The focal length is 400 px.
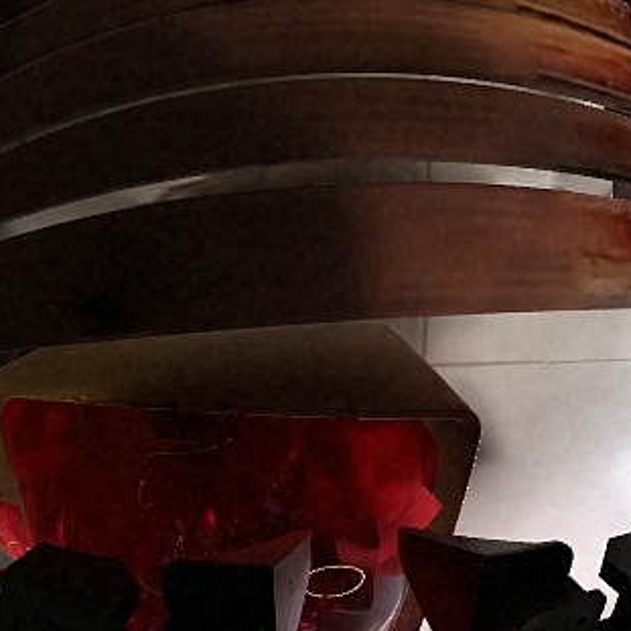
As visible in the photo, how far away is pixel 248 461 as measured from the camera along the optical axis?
17.1cm

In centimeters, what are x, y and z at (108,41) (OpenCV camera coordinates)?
(-9.9, -13.6, 14.3)

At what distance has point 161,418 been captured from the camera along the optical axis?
0.174m

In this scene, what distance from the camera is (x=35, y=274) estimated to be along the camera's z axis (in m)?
0.161

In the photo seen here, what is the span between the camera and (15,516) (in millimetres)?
141

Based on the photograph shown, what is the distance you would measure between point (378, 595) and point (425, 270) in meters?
0.172

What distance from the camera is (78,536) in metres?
0.138

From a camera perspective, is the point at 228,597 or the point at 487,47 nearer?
the point at 228,597

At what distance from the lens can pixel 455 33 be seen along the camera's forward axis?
0.147 meters

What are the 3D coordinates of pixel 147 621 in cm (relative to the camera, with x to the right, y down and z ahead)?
(-7.3, 12.7, 12.1)

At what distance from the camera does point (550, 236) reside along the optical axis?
0.535 feet

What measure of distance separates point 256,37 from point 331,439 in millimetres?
191

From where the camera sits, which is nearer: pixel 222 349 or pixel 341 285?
pixel 341 285

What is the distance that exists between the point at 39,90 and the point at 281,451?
0.222 meters

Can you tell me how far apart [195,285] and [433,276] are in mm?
102

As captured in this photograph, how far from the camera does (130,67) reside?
0.148 meters
